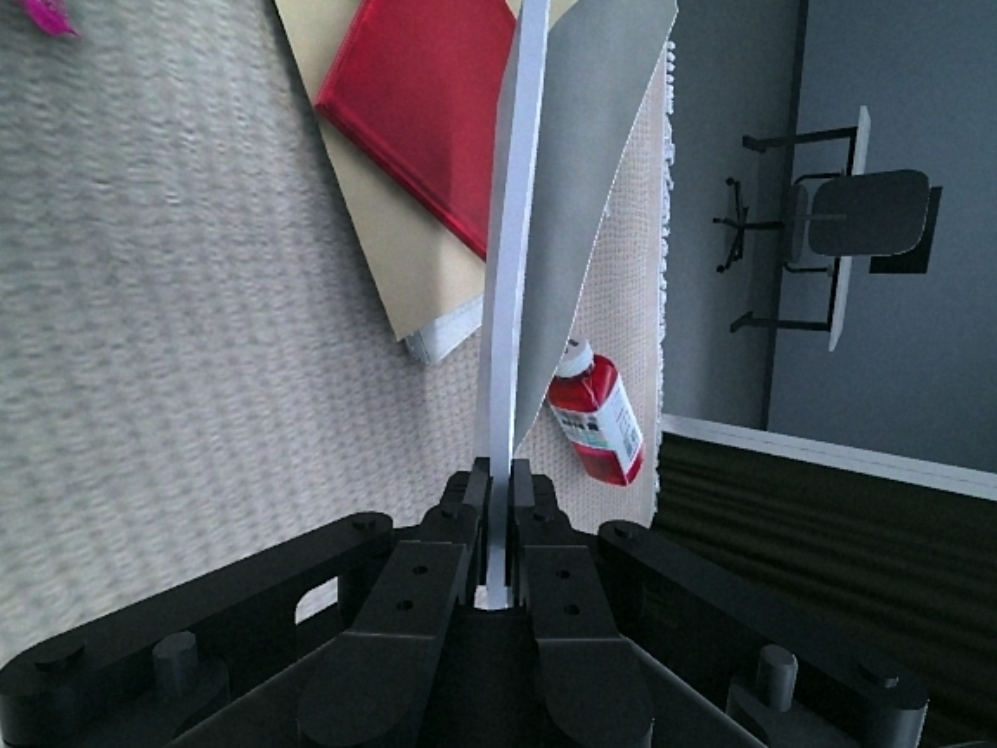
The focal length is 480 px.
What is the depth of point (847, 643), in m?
0.075
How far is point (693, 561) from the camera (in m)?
0.095
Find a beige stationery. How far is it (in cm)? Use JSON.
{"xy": [438, 284], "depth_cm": 31.1}
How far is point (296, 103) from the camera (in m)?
0.241
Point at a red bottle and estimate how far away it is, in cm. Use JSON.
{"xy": [592, 404], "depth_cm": 42.5}
